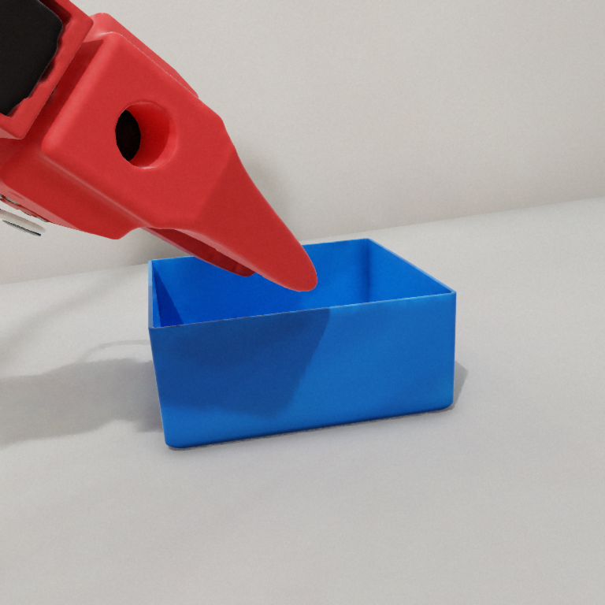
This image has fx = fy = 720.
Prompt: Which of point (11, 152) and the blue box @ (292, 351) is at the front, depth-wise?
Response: point (11, 152)

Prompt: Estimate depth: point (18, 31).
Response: 143 mm

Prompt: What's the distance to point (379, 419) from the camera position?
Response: 261 mm

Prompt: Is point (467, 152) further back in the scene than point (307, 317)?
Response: yes

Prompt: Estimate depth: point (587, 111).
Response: 670 mm

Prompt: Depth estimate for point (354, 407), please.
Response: 257 mm

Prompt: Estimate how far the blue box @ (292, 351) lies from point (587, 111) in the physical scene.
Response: 538 mm

